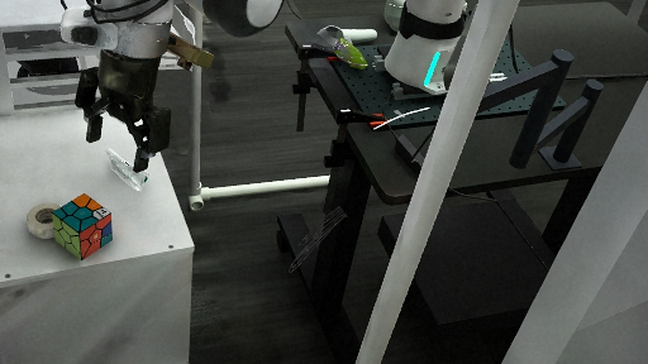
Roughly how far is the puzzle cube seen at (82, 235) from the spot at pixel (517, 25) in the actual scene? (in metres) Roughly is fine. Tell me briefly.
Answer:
The distance is about 1.3 m.
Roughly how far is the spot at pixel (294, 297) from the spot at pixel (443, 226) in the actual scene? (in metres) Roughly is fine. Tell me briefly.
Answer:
The distance is about 0.5 m.
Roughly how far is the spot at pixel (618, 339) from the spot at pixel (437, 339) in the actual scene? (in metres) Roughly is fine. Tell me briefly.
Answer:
The distance is about 1.6 m.
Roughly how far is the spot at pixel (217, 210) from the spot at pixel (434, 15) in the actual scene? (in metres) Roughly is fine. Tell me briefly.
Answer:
The distance is about 1.1 m.
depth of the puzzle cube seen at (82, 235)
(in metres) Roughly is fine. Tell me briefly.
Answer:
1.0 m, roughly.
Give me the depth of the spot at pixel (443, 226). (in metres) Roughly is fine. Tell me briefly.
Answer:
Maybe 2.2 m.
